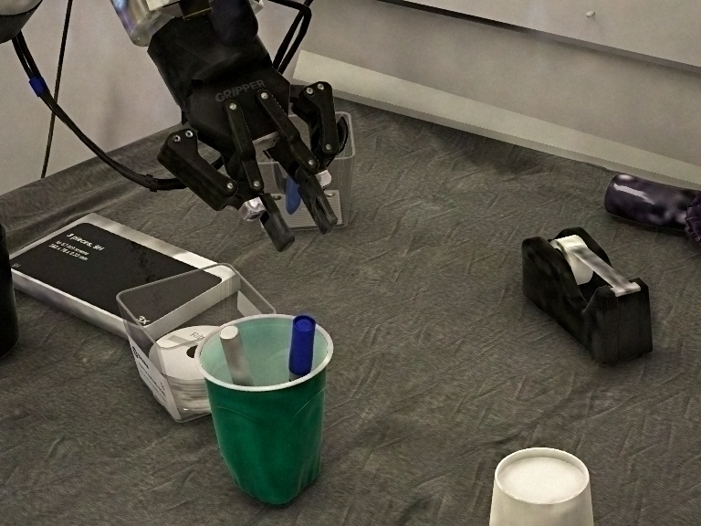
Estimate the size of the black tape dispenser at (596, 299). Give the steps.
Physical size ≈ 14.6 cm
Opposite edges: (527, 238), (652, 348)
Size in the image = √((652 - 527)² + (348 - 238)²) = 167 px
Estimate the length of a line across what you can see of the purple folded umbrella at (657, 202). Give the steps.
Physical size ≈ 4.1 cm
Opposite edges: (650, 225), (664, 183)
Size in the image = √((664 - 650)² + (225 - 183)²) = 44 px
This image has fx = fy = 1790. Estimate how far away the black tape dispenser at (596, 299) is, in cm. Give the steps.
Depth = focal length × physical size / size in the image = 1790 × 14.6 / 167 = 156.5 cm
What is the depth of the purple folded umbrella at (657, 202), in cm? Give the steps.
Depth = focal length × physical size / size in the image = 1790 × 4.1 / 44 = 166.8 cm
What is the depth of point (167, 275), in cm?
159.2
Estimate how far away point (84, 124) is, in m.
2.273
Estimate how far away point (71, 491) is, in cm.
135.2
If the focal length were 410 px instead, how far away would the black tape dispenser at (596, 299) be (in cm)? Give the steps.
Depth = focal length × physical size / size in the image = 410 × 14.6 / 167 = 35.8 cm
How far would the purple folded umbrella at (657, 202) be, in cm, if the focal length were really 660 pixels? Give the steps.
Depth = focal length × physical size / size in the image = 660 × 4.1 / 44 = 61.5 cm
